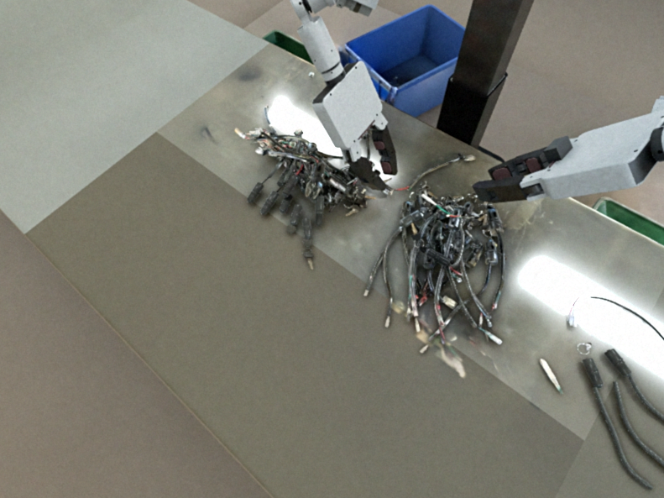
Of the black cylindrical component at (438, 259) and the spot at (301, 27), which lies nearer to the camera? the spot at (301, 27)
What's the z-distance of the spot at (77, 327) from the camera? ~175.7 cm
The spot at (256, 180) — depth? ~110.5 cm
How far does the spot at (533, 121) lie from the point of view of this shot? ~220.0 cm
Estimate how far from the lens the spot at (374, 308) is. ~91.2 cm
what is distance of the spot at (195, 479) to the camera ~145.1 cm
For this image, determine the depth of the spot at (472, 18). ~107.1 cm
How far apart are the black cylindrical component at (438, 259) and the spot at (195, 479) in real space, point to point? ~127.3 cm
